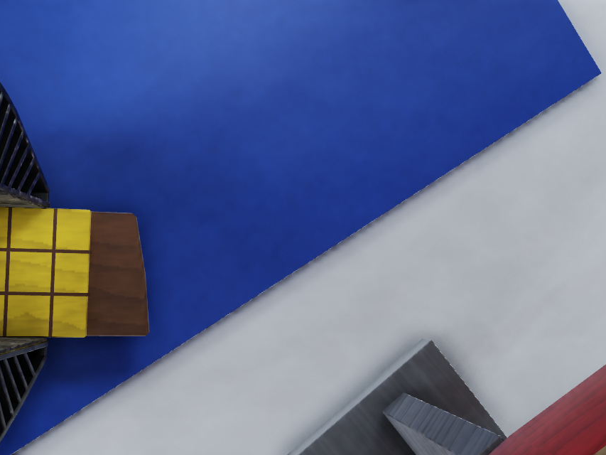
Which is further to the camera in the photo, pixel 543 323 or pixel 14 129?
pixel 543 323

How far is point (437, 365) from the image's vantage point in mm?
227

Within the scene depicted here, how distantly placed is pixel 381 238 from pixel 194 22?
0.261 feet

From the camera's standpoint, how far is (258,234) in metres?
0.227

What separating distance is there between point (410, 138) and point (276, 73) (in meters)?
0.042

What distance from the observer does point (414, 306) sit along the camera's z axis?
0.237m

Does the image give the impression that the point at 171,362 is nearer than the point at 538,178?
Yes

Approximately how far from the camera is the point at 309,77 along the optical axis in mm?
233

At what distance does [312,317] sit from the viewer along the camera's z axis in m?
0.232

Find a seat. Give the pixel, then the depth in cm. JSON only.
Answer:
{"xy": [5, 288], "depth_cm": 19.1}

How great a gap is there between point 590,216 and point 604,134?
0.084 ft

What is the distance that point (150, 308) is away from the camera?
221 mm

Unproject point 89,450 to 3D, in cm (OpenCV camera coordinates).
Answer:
(-5.6, 5.9, 21.9)

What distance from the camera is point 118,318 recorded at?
199 mm

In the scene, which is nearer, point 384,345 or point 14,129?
point 14,129

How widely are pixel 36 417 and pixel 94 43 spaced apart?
0.326ft

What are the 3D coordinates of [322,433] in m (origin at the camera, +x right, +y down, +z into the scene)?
(0.005, 0.055, 0.221)

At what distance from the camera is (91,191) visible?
0.220 m
